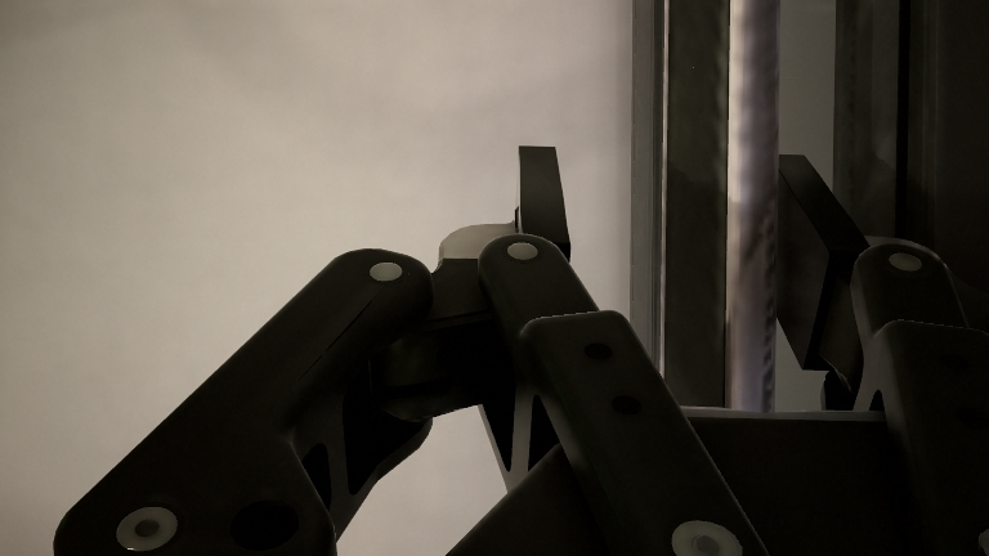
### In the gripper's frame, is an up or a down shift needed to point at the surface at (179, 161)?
down

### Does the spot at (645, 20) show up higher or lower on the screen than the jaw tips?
higher

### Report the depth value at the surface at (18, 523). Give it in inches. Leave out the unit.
14.2

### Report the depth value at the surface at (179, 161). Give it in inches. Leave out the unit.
14.1

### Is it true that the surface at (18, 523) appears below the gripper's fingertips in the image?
yes

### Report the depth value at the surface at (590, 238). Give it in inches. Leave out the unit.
14.2

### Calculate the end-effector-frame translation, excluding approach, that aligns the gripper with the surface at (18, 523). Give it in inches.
8.5 to the left; 7.6 down

